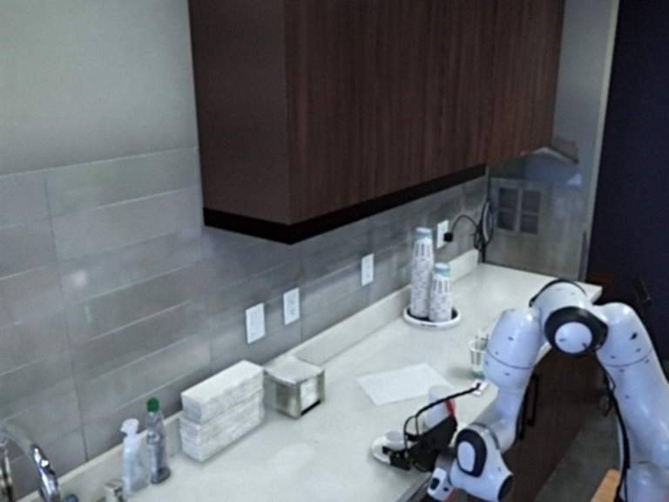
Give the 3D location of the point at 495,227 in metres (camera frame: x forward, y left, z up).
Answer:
(3.170, -0.829, 0.124)

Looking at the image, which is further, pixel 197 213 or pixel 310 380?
pixel 310 380

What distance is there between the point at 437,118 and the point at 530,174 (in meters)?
1.22

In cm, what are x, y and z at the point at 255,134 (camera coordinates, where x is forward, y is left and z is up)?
(146.8, 18.8, 27.8)

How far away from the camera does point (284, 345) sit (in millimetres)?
2040

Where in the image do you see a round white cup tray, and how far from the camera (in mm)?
(454,312), 2583 mm

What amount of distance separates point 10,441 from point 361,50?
4.030ft

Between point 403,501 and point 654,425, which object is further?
point 403,501

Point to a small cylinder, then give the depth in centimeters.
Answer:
(113, 488), 148.3 centimeters

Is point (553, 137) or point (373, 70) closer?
point (373, 70)

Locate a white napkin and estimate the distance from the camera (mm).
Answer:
(374, 383), 2051 mm

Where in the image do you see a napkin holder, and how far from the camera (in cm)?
(290, 397), 184.3 cm

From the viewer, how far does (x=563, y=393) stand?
2.74 m

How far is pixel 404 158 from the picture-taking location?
72.41 inches

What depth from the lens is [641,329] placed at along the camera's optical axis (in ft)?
4.18

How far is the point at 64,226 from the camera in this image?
1.35 metres

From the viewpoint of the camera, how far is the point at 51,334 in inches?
53.88

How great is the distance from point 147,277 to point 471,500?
4.204ft

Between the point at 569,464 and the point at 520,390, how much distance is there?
1.97 m

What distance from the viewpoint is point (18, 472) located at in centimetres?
136.4

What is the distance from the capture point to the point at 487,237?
3.22 meters

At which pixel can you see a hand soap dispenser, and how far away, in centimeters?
(137, 463), 152.3 centimeters
